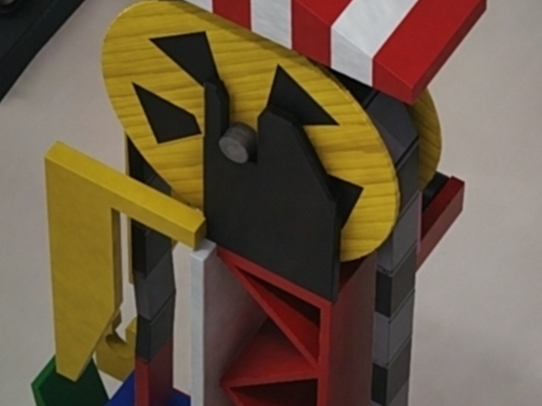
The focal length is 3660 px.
Q: In three-dimensional space, how far apart are point (34,5) and point (10,140)? Tell me briefly.
A: Straight line: 2.0 inches.
Q: Does the gap between the lens and point (468,391) exceed 70 inches? Reply YES or NO.
A: NO.
Q: Say whether point (10,140) sits closer to the lens than point (367,130) does. Reply YES or NO.
A: NO.
Q: How far is point (34,5) from where the picture was taken? Tell me briefly.
A: I'd say 50.7 inches.
Q: How far back from the lens is point (405,369)? Tell me briefly.
A: Estimated at 35.2 inches.
Q: How far from the camera would you say point (67,315) is? Tell me briefly.
A: Close to 36.4 inches.
